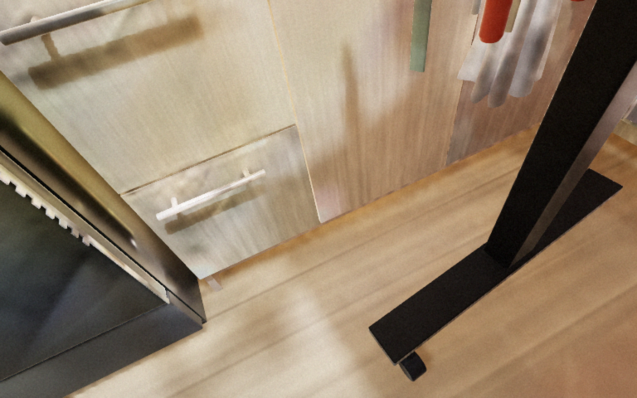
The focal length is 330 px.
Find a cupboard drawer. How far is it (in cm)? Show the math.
Position in the image: (258, 206)
Edges: (159, 236), (309, 176)
Apparent size = √((309 − 159)² + (236 − 176)²) = 162 px
Real size ≈ 30.0 cm
Depth = focal length × real size ÷ apparent size = 330 × 30.0 ÷ 162 = 61.1 cm
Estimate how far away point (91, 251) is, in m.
0.441
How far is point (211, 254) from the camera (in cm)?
69.1
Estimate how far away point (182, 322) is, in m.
0.668
